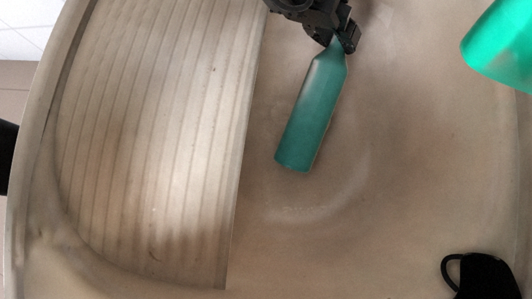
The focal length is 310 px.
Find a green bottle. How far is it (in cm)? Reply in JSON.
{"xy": [320, 83], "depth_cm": 46.5}
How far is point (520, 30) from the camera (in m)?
0.164
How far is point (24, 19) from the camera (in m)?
0.867
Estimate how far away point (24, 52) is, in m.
1.218
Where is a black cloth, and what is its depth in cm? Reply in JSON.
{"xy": [487, 282], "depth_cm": 23.3}
